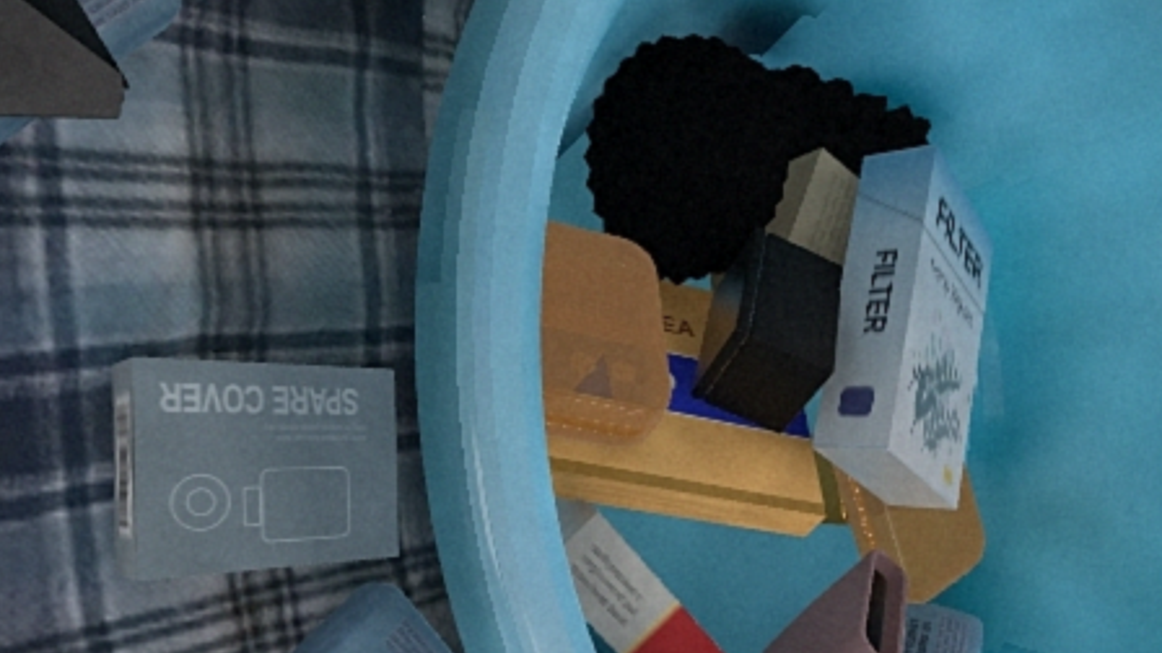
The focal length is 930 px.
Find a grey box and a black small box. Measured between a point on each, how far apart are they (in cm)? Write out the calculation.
Grey box: at (216, 446), depth ≈ 20.7 cm
Black small box: at (789, 343), depth ≈ 23.6 cm
Difference in the image plane ≈ 13.5 cm
Depth difference = 23.6 − 20.7 = 2.9 cm
Total distance = √(difference in the image plane² + depth difference²) = √(13.5² + 2.9²) = 13.8 cm
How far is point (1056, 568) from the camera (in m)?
0.341
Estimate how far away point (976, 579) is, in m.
0.358
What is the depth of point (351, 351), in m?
0.248
